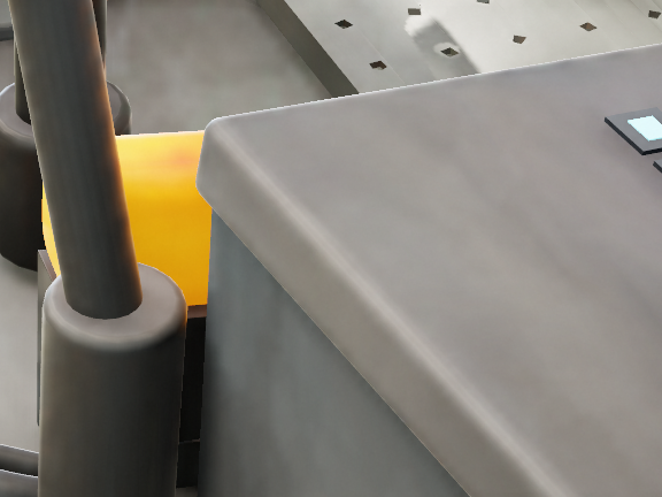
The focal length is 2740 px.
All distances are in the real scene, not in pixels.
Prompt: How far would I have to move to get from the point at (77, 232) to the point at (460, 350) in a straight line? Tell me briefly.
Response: Best guess: 12.3 centimetres.

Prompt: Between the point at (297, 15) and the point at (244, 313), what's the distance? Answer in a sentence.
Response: It comes to 26.9 centimetres.

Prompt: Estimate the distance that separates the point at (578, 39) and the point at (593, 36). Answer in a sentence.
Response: It comes to 0.6 centimetres.

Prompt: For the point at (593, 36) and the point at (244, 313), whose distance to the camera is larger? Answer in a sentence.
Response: The point at (593, 36) is the farther one.

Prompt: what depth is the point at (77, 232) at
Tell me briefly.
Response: 62.0 centimetres.

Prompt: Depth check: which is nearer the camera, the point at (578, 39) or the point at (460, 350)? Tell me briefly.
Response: The point at (460, 350), by the look of it.

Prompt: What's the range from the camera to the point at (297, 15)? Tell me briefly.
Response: Roughly 87.8 centimetres.

